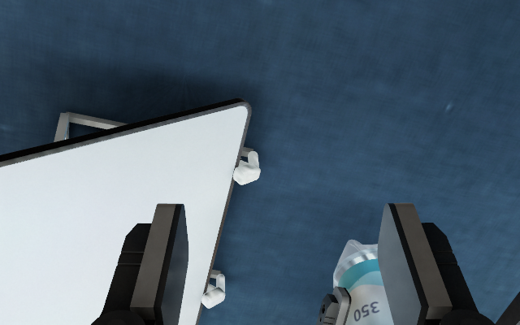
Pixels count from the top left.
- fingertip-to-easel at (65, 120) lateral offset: left by 15.1 centimeters
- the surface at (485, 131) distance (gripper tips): 33.0 centimeters
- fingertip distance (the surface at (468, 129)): 32.2 centimeters
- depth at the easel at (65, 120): 40.6 centimeters
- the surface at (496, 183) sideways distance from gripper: right by 19.2 centimeters
